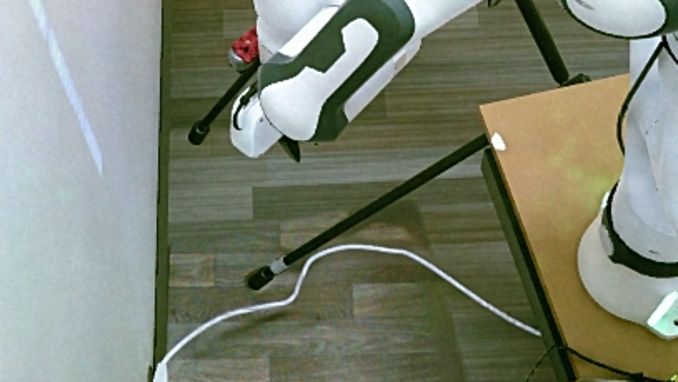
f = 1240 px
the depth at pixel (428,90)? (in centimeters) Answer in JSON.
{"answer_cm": 243}
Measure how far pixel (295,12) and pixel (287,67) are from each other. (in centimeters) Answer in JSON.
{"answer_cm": 10}
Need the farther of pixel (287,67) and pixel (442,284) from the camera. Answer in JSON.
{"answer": "pixel (442,284)"}
